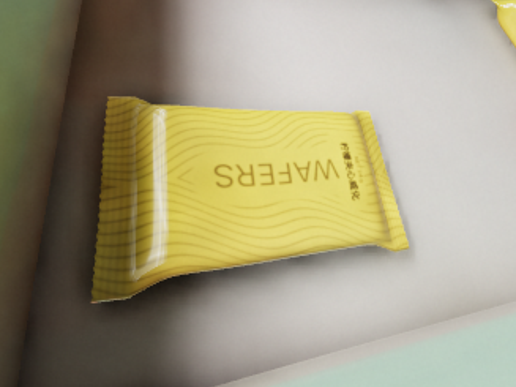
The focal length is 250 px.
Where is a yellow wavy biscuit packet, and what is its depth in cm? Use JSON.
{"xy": [150, 228], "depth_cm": 6.9}
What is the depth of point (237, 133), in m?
0.09
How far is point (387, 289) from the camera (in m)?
0.09
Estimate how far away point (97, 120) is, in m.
0.09
